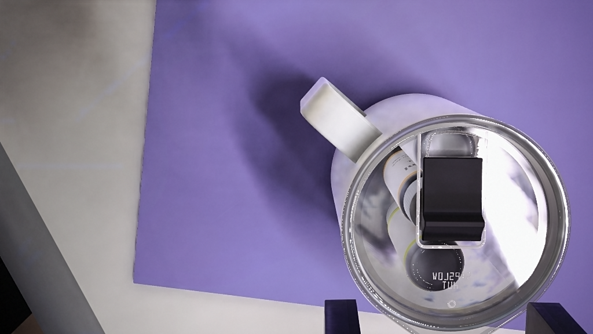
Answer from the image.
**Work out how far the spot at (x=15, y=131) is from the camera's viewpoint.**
Roughly 361 mm.

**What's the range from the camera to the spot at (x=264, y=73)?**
352 mm from the camera.

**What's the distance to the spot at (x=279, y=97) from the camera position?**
354 mm or so.

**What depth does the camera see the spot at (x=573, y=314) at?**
I'd say 375 mm.

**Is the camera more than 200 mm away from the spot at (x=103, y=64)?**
Yes.

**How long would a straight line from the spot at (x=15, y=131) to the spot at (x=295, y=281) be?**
approx 165 mm

